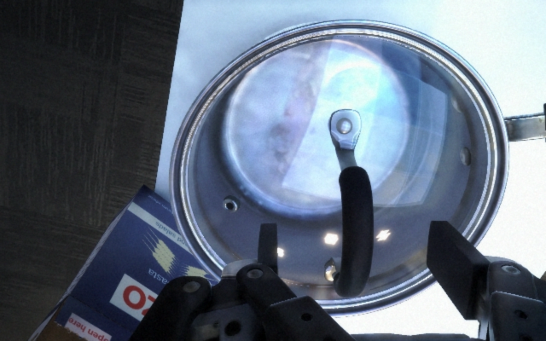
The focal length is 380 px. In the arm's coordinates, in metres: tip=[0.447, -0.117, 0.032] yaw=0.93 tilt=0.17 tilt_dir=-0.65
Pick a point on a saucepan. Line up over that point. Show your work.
Saucepan: at (536, 128)
Where the gripper would land: (341, 206)
Error right in the image ≈ 0.100 m
Error up in the image ≈ 0.032 m
Image right, in the arm's axes = (cos(yaw), sin(yaw)) = (cos(0.93), sin(0.93)) = (0.598, 0.802)
Image up, in the arm's axes = (-sin(yaw), cos(yaw)) = (-0.802, 0.598)
Move = error right · image right + error up · image up = 0.100 · (0.598, 0.802) + 0.032 · (-0.802, 0.598) = (0.034, 0.099) m
Target = tip + move = (0.447, -0.117) + (0.034, 0.099) = (0.481, -0.018) m
Distance to move = √(0.034² + 0.099²) = 0.105 m
Lined up before moving (within 0.02 m)? 0.105 ≥ 0.02, so no
